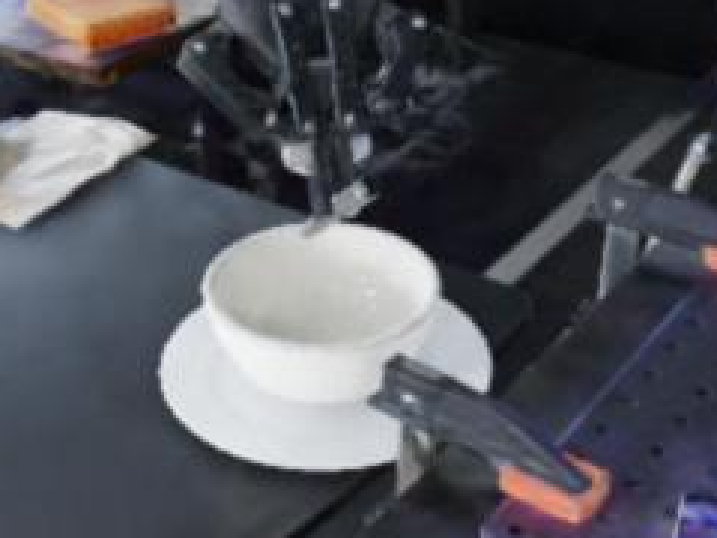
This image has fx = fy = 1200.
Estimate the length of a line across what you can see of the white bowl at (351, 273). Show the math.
Actual size ~ 12.1 cm
Opposite edges: (209, 313), (435, 313)
Size in pixels = 435 - 209 = 226 px
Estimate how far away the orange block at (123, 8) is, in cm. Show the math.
Actual size ~ 20.0 cm
Opposite edges: (29, 8), (176, 8)
Size in pixels = 176 - 29 = 147 px
Distance from the camera = focal length * actual size / size in pixels = 1200 * 20.0 / 147 = 163.3 cm
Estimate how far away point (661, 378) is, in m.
0.548
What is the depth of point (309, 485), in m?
0.626
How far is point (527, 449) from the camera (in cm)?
47.9
